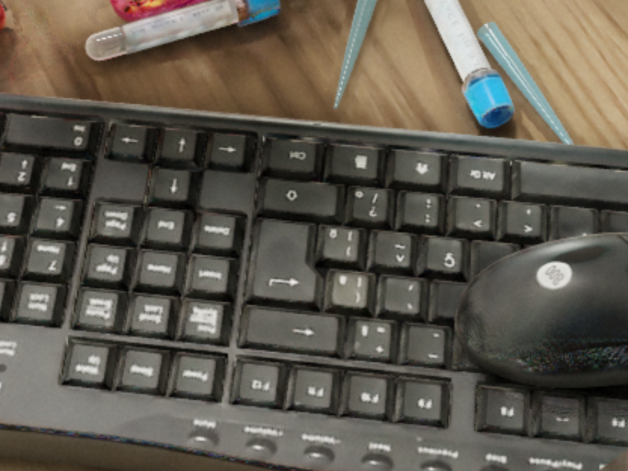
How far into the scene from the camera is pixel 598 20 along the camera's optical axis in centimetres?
75.5

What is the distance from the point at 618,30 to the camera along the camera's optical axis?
29.62 inches

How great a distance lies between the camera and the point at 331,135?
0.696 metres

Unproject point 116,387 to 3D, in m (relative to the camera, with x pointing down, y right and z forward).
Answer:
(0.054, -0.070, 0.631)

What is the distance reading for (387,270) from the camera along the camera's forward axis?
66.3 centimetres

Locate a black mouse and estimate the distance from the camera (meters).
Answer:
(581,304), 0.619 meters

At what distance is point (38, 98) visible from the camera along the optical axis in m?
0.704

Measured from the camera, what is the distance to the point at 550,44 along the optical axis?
748mm

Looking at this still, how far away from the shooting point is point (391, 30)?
2.457 feet

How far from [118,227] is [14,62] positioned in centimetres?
11.1

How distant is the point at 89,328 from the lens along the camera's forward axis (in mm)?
642

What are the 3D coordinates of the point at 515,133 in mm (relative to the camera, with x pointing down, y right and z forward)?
(-41, 81, 725)
